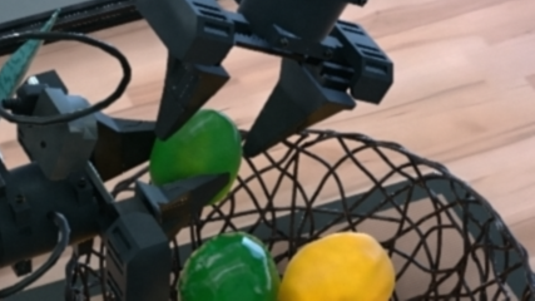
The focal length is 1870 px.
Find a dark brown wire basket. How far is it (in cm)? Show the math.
Location: (198, 223)
Edge pixels: (238, 184), (526, 249)
Size in the image = √((526 - 238)² + (249 - 184)²) = 295 px
Physical size ≈ 21.6 cm
Distance = focal length × physical size / size in the image = 1870 × 21.6 / 295 = 136.9 cm
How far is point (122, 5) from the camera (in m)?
1.576
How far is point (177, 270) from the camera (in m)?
1.331
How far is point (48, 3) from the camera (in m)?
2.911
